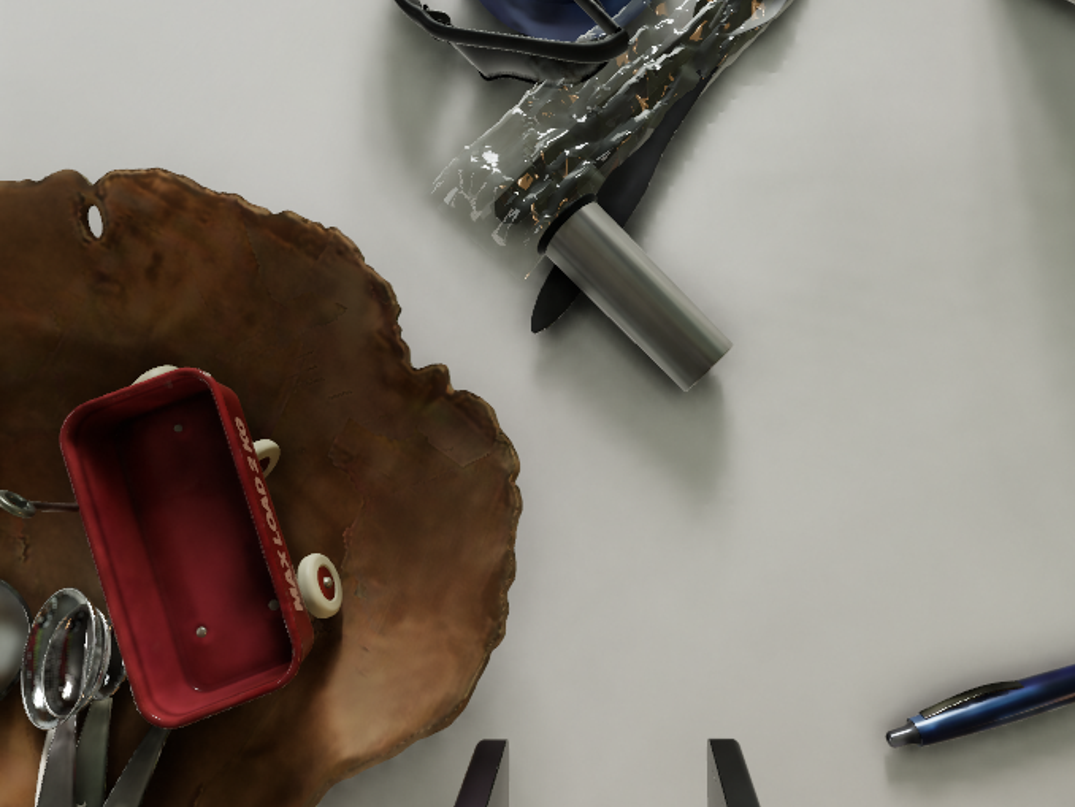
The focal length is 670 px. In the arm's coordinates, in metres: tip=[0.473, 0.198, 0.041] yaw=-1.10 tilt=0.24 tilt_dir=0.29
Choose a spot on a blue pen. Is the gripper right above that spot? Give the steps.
Blue pen: pixel (1058, 692)
Going straight down, the gripper lands at: (594, 663)
Error right in the image ≈ 0.173 m
Error up in the image ≈ -0.008 m
Image right, in the arm's axes = (cos(yaw), sin(yaw)) = (cos(-1.10), sin(-1.10)) = (0.454, -0.891)
Image up, in the arm's axes = (-sin(yaw), cos(yaw)) = (0.891, 0.454)
Move = error right · image right + error up · image up = 0.173 · (0.454, -0.891) + (-0.008) · (0.891, 0.454) = (0.071, -0.158) m
Goal = tip + move = (0.473, 0.198) + (0.071, -0.158) = (0.544, 0.040) m
Distance to move = √(0.071² + (-0.158)²) = 0.173 m
Lined up (within 0.02 m)? 0.173 ≥ 0.02, so no
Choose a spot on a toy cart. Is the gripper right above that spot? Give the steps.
Toy cart: pixel (197, 455)
Going straight down, the gripper lands at: (594, 663)
Error right in the image ≈ -0.131 m
Error up in the image ≈ 0.074 m
Image right, in the arm's axes = (cos(yaw), sin(yaw)) = (cos(-1.10), sin(-1.10)) = (0.454, -0.891)
Image up, in the arm's axes = (-sin(yaw), cos(yaw)) = (0.891, 0.454)
Move = error right · image right + error up · image up = -0.131 · (0.454, -0.891) + 0.074 · (0.891, 0.454) = (0.006, 0.150) m
Goal = tip + move = (0.473, 0.198) + (0.006, 0.150) = (0.479, 0.348) m
Distance to move = √(0.006² + 0.150²) = 0.150 m
Lined up (within 0.02 m)? 0.150 ≥ 0.02, so no
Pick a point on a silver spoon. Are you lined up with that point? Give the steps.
Silver spoon: pixel (80, 669)
Going straight down, the gripper lands at: (594, 663)
Error right in the image ≈ -0.181 m
Error up in the image ≈ 0.002 m
Image right, in the arm's axes = (cos(yaw), sin(yaw)) = (cos(-1.10), sin(-1.10)) = (0.454, -0.891)
Image up, in the arm's axes = (-sin(yaw), cos(yaw)) = (0.891, 0.454)
Move = error right · image right + error up · image up = -0.181 · (0.454, -0.891) + 0.002 · (0.891, 0.454) = (-0.080, 0.162) m
Goal = tip + move = (0.473, 0.198) + (-0.080, 0.162) = (0.393, 0.360) m
Distance to move = √((-0.080)² + 0.162²) = 0.181 m
Lined up (within 0.02 m)? 0.181 ≥ 0.02, so no
